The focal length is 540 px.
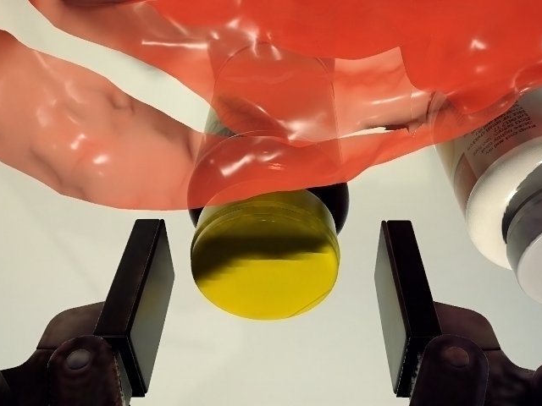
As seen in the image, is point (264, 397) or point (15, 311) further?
point (264, 397)

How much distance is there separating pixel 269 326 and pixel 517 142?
0.645ft

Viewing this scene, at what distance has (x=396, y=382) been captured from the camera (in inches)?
4.54

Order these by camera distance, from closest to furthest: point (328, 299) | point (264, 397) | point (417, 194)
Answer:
point (417, 194), point (328, 299), point (264, 397)

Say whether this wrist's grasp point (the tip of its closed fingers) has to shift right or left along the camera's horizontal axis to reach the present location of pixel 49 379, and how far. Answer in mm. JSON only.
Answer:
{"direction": "left", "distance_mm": 40}

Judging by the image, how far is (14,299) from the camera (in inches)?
12.21

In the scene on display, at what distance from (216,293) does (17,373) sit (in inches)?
2.14

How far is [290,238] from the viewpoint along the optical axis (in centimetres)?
13.3

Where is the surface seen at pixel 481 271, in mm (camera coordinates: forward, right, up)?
(287, 114, -37)

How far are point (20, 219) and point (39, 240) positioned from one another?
15 millimetres

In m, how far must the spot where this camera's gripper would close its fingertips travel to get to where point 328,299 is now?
0.169

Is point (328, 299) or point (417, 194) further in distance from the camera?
point (328, 299)

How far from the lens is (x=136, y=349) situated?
11.2 centimetres

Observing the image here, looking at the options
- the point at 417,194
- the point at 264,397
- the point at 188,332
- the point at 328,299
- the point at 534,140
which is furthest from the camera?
the point at 264,397

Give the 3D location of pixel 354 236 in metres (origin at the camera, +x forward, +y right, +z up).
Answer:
(0.275, 0.043, -0.017)

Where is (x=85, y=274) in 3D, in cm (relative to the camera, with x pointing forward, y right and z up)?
(29.7, -10.1, -3.9)

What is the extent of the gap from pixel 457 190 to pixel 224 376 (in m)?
0.223

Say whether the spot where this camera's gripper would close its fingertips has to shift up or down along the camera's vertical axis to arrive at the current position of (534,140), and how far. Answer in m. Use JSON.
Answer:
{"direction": "up", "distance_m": 0.028}

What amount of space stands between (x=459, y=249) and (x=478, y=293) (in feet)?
0.124

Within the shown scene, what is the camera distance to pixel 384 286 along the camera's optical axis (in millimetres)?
128

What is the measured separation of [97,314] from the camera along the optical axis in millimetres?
114

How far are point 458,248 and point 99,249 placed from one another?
0.188 metres

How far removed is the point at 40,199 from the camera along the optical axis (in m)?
0.266

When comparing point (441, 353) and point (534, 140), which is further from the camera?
point (534, 140)

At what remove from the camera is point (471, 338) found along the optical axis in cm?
10.7

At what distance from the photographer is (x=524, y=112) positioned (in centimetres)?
17.2

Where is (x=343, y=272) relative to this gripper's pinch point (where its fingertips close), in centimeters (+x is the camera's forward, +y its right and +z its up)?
(14.6, 3.9, -2.8)
